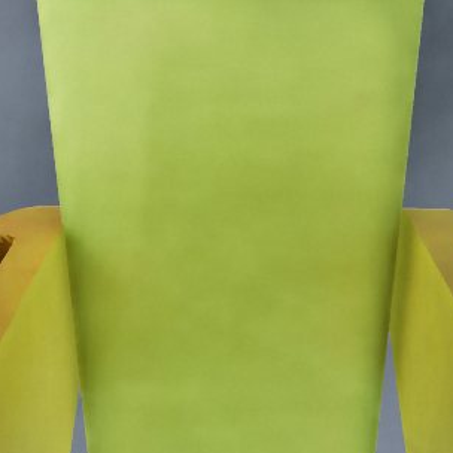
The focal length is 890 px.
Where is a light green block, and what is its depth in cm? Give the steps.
Location: (194, 255)
Endpoints: (64, 227), (398, 227)
Size in pixels = 398 − 64 = 334 px
Actual size ≈ 3.0 cm
Distance = focal length × actual size ÷ size in pixels = 890 × 3.0 ÷ 334 = 8.0 cm
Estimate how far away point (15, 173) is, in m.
0.153
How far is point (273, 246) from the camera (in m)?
0.082
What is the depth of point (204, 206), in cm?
7.9
